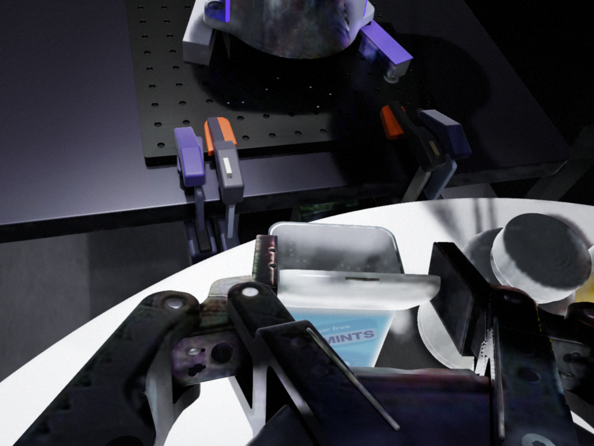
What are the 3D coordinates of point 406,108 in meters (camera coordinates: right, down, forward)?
(0.114, -0.119, 0.502)

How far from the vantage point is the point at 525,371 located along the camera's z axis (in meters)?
0.092

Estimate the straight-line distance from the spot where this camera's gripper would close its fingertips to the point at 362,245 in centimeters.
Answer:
5.6

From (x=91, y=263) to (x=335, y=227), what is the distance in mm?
1348

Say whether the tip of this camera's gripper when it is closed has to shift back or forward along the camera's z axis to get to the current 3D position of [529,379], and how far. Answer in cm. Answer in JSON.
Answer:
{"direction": "back", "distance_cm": 8.4}

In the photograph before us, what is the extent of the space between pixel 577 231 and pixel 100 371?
0.344 metres

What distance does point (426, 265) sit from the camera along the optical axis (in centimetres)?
31.2

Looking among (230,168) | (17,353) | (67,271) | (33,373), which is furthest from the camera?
(67,271)

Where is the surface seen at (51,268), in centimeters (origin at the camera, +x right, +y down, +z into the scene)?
(-70.6, 13.2, 138.5)

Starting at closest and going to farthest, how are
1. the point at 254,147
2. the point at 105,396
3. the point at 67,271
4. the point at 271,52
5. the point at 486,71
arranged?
the point at 105,396 → the point at 254,147 → the point at 271,52 → the point at 486,71 → the point at 67,271

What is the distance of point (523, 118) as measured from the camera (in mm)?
543

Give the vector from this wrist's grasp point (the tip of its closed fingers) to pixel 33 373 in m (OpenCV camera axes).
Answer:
(-0.156, 0.065, 0.077)

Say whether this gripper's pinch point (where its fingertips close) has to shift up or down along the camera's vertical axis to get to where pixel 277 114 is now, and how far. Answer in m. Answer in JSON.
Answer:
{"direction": "up", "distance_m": 0.119}

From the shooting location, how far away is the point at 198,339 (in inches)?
4.50

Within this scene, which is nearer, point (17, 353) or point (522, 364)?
point (522, 364)

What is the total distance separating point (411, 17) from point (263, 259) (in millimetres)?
575

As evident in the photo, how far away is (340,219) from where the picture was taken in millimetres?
324

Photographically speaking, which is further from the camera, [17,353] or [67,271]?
[67,271]

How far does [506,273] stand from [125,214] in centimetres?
30.4

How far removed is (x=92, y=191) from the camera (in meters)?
0.404

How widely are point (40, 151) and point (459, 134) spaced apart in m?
0.369

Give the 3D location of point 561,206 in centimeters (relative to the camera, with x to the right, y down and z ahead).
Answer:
(19.3, -1.2, 35.2)

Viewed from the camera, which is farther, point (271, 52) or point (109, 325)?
point (271, 52)

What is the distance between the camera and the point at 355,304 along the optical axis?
16.4 centimetres

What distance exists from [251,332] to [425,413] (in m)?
0.039

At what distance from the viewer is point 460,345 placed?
0.463 ft

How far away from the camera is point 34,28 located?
0.504 metres
